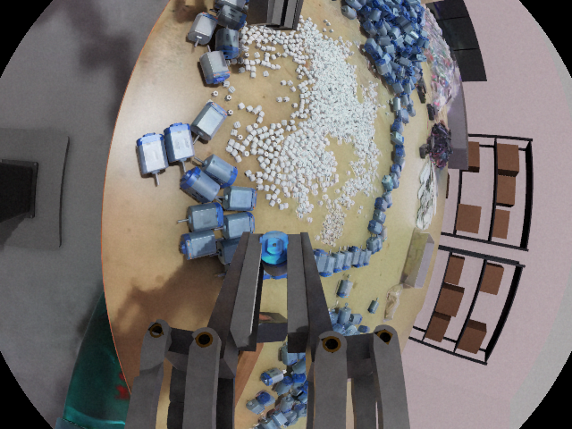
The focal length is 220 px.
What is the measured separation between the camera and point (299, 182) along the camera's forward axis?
22.0 centimetres

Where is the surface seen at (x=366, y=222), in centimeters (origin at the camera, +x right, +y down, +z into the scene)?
(13.0, 1.4, 33.6)

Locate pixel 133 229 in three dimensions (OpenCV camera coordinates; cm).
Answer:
(-10.8, 1.0, 12.9)

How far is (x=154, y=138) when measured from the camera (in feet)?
0.383

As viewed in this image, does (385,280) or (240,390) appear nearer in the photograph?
(240,390)

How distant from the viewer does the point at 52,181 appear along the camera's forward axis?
43.4 centimetres

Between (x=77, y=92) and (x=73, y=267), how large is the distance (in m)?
0.667

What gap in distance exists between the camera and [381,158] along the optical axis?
345 millimetres

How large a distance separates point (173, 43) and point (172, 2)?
0.160 ft

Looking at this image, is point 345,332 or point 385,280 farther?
point 385,280

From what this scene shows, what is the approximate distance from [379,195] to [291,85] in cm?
24.1

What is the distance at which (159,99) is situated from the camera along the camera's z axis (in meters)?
0.125

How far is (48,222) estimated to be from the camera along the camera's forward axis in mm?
436

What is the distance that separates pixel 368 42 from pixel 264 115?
0.252 meters

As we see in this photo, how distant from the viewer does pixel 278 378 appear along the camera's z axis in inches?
8.82

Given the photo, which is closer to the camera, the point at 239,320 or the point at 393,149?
the point at 239,320

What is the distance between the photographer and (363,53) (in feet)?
0.932
